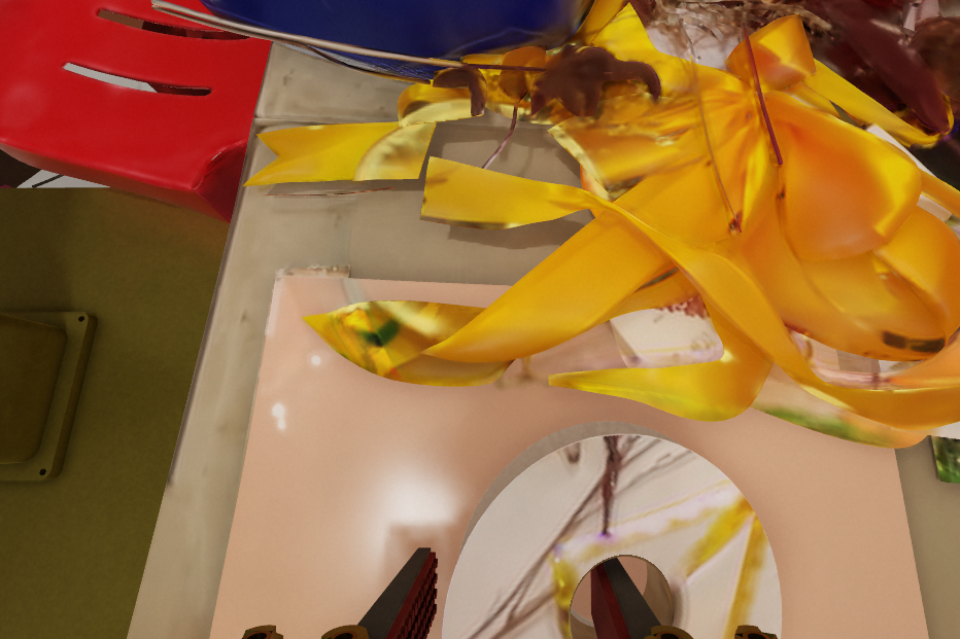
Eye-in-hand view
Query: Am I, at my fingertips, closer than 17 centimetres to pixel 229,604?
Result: yes
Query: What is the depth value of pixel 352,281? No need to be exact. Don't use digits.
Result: twenty-one centimetres
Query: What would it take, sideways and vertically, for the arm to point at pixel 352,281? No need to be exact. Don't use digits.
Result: left: seven centimetres and up: eleven centimetres
